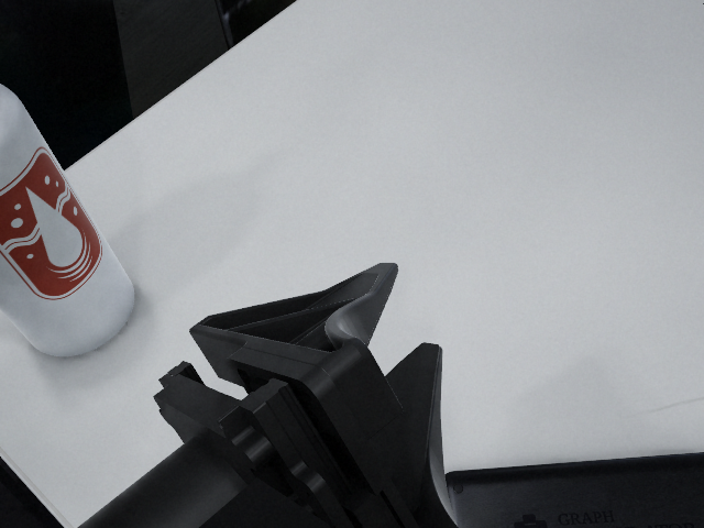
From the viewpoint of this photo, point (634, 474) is 432 mm away.
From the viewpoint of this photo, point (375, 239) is 586 mm away.
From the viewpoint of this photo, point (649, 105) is 651 mm away.
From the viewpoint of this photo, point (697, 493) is 420 mm away.
